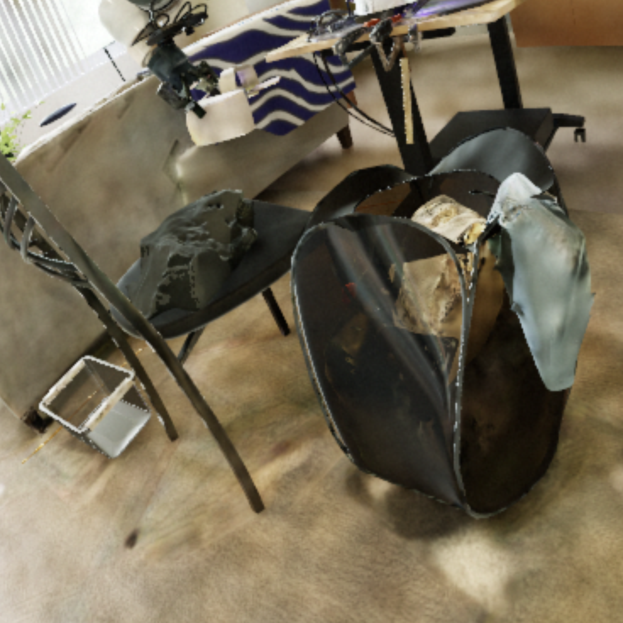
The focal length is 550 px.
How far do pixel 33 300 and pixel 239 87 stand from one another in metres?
1.065

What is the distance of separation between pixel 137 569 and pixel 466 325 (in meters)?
0.979

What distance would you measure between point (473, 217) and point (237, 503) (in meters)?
0.823

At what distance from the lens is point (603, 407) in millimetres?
1046

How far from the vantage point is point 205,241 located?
1.059 metres

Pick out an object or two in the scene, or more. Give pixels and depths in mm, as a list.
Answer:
- plastic storage box (93,398): 1737 mm
- black laundry hamper (427,415): 797 mm
- black chair (270,227): 1152 mm
- headset (220,110): 1027 mm
- dark clothing (175,276): 1007 mm

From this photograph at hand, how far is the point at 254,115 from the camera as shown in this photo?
2.053 metres

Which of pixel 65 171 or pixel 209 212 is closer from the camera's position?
pixel 209 212

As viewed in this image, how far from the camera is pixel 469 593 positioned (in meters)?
0.859

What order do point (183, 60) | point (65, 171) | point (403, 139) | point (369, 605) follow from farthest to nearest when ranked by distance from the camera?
point (65, 171) → point (403, 139) → point (183, 60) → point (369, 605)

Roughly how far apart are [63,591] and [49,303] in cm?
88.9

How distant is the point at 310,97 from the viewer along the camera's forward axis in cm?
228.1

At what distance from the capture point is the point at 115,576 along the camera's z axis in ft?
3.856

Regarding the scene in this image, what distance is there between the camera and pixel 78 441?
165.0 cm

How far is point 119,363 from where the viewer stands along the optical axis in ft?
6.296

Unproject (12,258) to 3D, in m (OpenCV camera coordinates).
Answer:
(-0.914, -0.166, 1.520)

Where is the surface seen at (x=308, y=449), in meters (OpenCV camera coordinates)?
(-0.010, 0.324, 1.279)

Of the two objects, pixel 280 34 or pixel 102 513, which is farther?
pixel 280 34
